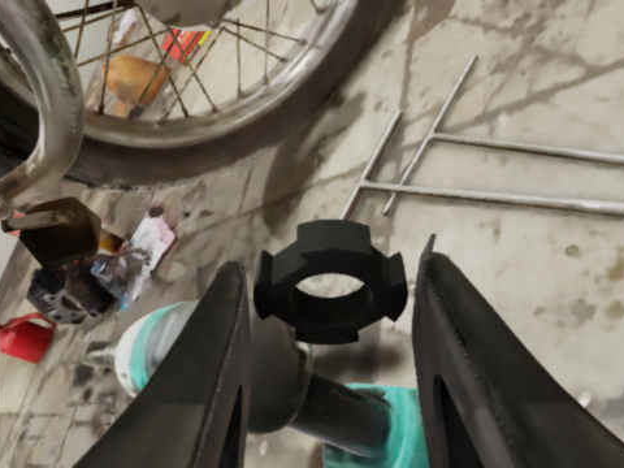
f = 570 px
(1) Find the real distance, not the image one, between the black lugged ring at (323,256) and pixel (315,394).
Solution: That's roughly 24.2 centimetres.
(2) which one closer to camera, the black lugged ring at (323,256) or the oil can at (34,339)?
Solution: The black lugged ring is nearer the lens.
(3) distance from camera to pixel (420,325)?
Solution: The camera is 9.1 centimetres from pixel (420,325).
(4) Distance from camera: which is greater, pixel (168,380) or pixel (425,364)?
Solution: Pixel (425,364) is further away.
